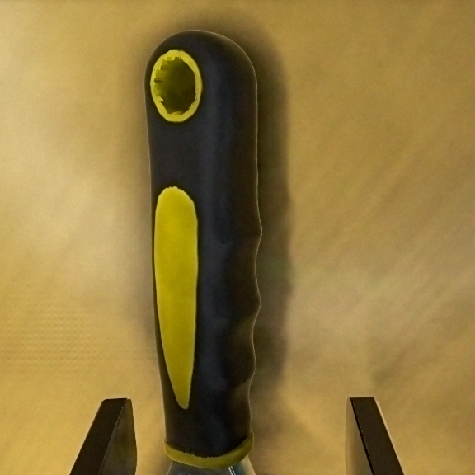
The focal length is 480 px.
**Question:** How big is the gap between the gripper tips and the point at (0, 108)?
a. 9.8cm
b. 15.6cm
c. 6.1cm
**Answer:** a

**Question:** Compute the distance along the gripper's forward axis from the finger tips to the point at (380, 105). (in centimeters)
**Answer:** 2.1cm

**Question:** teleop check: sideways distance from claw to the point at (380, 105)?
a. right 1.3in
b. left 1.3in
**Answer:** a

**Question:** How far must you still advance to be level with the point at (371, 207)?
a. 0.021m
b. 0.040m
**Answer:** a

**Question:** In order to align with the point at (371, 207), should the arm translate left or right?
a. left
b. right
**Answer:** b

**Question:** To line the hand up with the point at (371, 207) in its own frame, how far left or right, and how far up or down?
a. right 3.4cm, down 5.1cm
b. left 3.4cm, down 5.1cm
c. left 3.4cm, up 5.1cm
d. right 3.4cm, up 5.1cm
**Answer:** d

